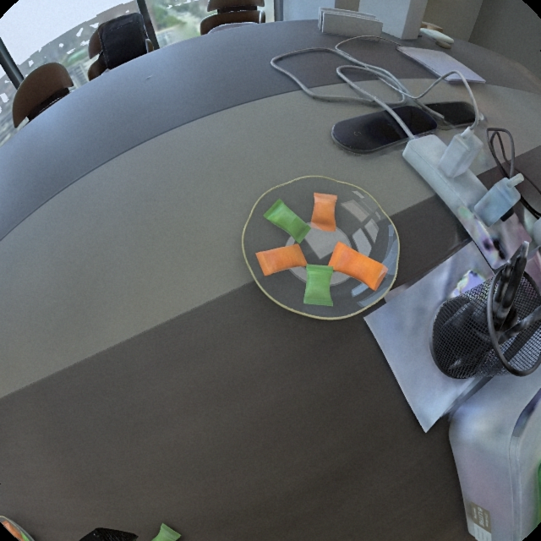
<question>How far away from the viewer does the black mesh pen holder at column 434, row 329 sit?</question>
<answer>21.9 centimetres</answer>
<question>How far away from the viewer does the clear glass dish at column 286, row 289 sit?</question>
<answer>23.2 centimetres</answer>
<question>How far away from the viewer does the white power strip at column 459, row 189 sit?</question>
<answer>25.4 centimetres</answer>
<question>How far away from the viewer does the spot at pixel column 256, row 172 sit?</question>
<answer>30.2 centimetres</answer>
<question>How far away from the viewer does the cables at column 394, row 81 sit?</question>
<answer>38.0 centimetres</answer>
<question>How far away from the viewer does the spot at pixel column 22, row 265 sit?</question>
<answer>27.0 centimetres</answer>
